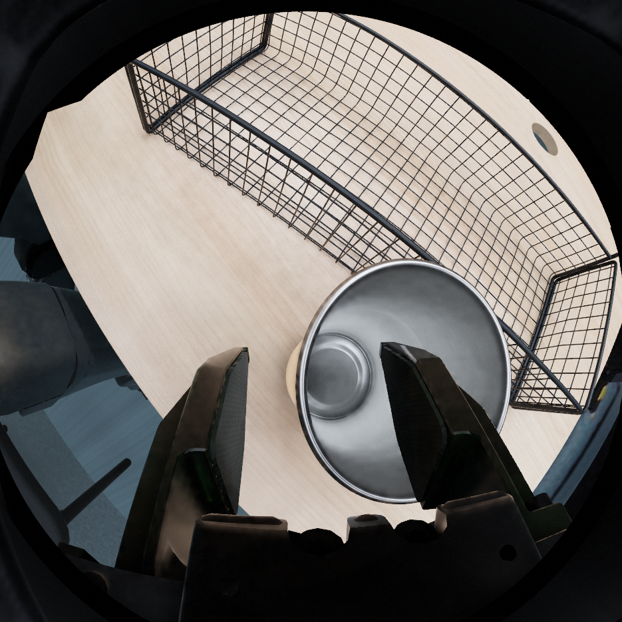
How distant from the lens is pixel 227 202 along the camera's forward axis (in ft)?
0.713

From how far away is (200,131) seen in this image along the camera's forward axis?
22.2cm

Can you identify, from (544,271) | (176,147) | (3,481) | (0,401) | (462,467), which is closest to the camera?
(3,481)

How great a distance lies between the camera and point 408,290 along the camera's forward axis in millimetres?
134

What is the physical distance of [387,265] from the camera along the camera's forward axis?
10.9cm

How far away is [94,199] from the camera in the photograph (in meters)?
0.196

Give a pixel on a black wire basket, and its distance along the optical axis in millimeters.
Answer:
(211, 82), 227 millimeters

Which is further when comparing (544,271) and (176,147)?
(544,271)

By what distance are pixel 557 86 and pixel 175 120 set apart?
0.276 metres

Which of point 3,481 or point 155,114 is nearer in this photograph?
point 3,481

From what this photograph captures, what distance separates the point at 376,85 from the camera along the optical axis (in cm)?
26.8

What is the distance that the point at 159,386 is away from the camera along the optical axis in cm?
18.9

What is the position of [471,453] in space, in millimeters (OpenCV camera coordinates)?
(31, 28, 57)

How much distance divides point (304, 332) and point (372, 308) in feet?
0.211

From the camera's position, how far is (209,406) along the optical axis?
6.5 cm

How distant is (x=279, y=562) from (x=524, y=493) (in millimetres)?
51

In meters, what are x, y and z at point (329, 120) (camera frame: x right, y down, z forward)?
(0.015, -0.157, 0.247)

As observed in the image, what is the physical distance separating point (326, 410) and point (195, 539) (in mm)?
188
